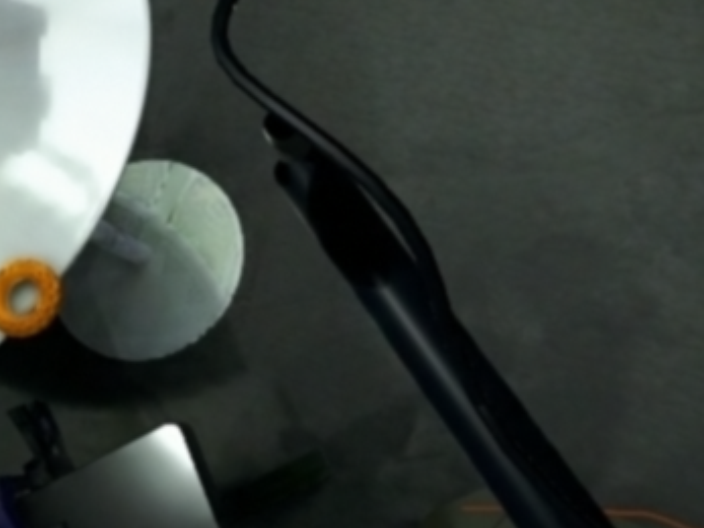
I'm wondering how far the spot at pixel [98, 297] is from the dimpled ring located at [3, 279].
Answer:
It's about 1.2 m.
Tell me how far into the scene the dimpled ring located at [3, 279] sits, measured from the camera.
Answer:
Depth: 0.7 m.
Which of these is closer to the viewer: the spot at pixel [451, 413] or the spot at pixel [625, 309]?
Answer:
The spot at pixel [451, 413] sits closer.
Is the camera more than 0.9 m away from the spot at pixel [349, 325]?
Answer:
Yep
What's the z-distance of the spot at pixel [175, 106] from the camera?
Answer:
Estimated at 1.9 m.
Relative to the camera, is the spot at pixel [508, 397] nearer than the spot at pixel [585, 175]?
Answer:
Yep
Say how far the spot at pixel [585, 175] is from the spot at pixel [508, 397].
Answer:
1.7 m
